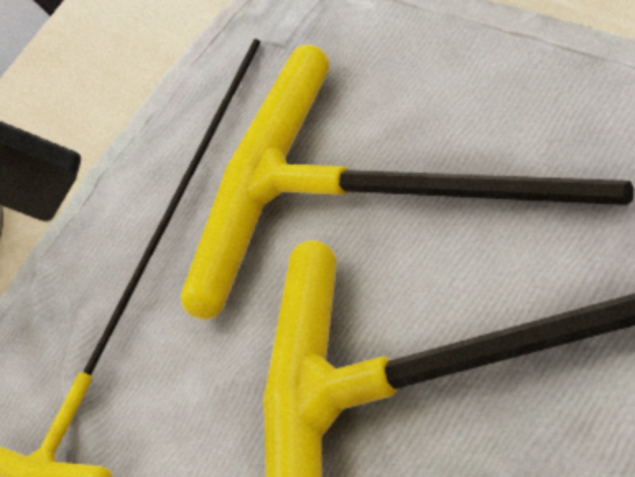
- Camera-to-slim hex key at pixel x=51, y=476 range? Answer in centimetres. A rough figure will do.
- 55 centimeters
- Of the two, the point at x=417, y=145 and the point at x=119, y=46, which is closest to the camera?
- the point at x=417, y=145
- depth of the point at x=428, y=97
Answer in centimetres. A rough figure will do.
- 57 centimeters
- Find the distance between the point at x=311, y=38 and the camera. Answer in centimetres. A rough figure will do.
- 63 centimeters
